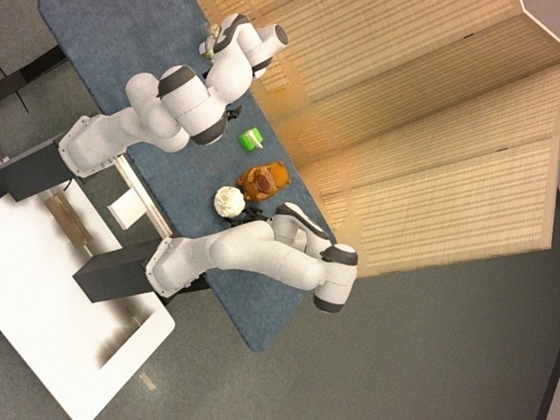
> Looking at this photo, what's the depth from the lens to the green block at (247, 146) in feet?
approx. 9.5 feet
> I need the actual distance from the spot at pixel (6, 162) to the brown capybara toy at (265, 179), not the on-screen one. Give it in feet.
approx. 3.3 feet
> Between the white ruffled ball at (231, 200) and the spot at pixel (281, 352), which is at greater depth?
the spot at pixel (281, 352)
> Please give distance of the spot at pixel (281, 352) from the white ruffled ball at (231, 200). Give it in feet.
approx. 4.8 feet
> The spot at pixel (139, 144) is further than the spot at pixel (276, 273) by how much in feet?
approx. 1.1 feet
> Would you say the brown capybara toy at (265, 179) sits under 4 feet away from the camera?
no
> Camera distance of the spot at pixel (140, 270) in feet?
approx. 8.5 feet
